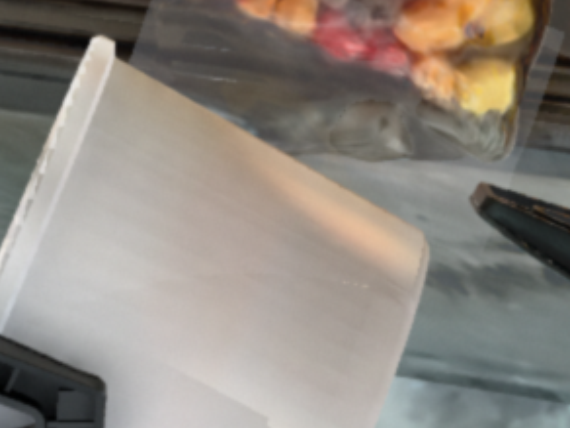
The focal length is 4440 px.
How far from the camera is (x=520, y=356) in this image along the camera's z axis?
1.20m

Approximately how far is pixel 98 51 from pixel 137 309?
5.4cm

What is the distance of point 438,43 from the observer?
40.02 inches

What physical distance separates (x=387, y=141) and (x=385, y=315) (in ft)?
0.76

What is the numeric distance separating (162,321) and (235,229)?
0.02 m

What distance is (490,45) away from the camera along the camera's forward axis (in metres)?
1.02

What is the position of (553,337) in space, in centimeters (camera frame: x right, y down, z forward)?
(7.1, 3.3, 117.4)

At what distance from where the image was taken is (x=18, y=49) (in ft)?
3.39

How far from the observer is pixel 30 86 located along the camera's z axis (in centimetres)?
104.9

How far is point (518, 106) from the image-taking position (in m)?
1.01

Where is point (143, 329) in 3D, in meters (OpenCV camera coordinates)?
(-0.025, 0.020, 0.774)

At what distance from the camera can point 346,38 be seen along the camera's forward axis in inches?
40.23

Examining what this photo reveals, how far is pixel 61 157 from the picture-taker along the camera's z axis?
77.5 centimetres

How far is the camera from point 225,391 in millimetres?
776

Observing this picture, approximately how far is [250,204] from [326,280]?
1.9 centimetres

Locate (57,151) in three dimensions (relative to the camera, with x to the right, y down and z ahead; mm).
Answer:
(-40, -11, 776)

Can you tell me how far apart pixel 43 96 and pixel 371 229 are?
10.39 inches

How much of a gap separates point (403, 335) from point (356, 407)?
17mm
